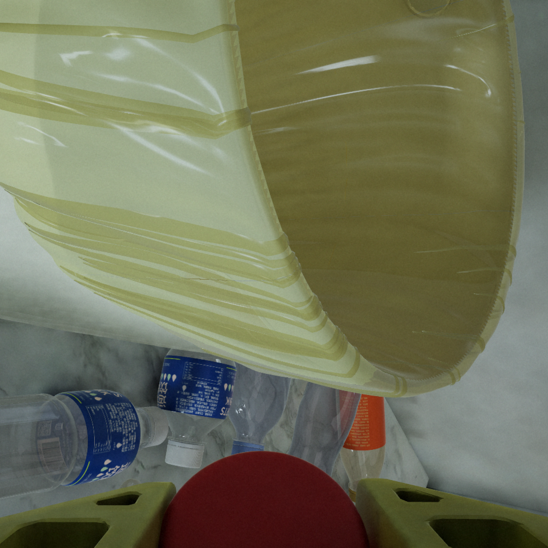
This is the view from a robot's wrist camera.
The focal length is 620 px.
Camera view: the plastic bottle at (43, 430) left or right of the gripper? Left, I think.
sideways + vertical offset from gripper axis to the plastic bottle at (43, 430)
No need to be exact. You'd move 13 cm left and 15 cm down.
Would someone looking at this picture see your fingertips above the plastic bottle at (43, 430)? No.
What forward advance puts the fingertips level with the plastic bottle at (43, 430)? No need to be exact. Approx. 25 cm.
